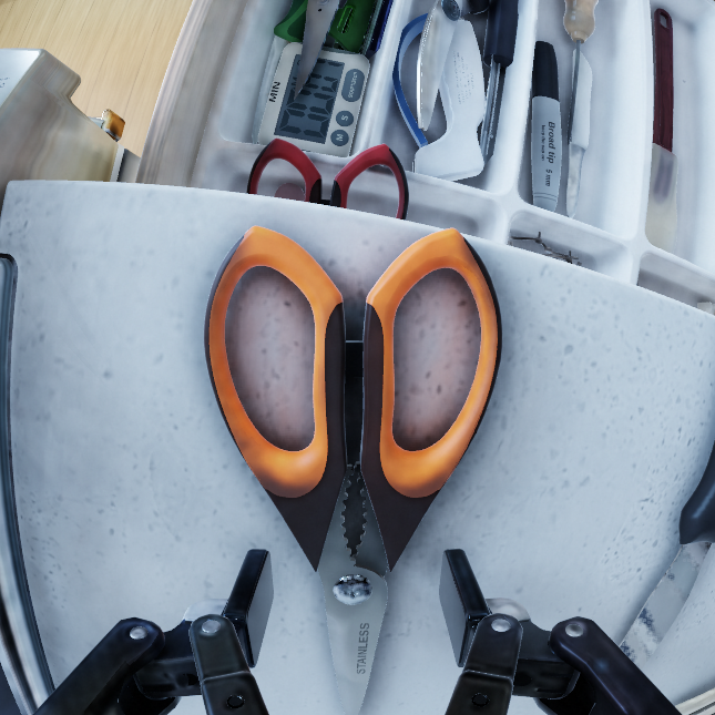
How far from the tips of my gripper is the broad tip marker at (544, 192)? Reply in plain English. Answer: It's 25.8 cm.
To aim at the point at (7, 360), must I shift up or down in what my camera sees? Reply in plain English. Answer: Up, in its own frame.
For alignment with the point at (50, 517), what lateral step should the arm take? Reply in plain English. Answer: From here, 13.1 cm to the left.
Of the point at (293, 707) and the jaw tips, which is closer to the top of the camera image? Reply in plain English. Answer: The jaw tips are closer to the top edge than the point at (293, 707).
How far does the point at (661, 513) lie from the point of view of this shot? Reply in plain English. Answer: The camera is 15.6 cm from the point at (661, 513).
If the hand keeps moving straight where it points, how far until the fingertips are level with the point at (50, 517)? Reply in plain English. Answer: About 0.9 cm along the axis.
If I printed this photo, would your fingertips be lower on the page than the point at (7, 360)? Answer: Yes.
